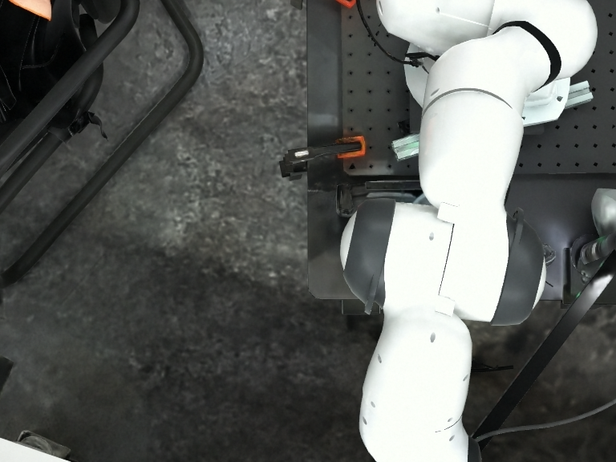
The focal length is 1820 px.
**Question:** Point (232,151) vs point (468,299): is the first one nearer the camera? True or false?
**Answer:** False.

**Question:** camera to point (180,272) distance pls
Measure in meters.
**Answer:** 3.18 metres.

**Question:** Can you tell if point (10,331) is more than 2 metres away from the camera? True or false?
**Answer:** True.

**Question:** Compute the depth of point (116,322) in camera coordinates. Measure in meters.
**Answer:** 3.17 metres.

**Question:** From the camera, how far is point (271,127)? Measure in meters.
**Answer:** 3.21 metres.

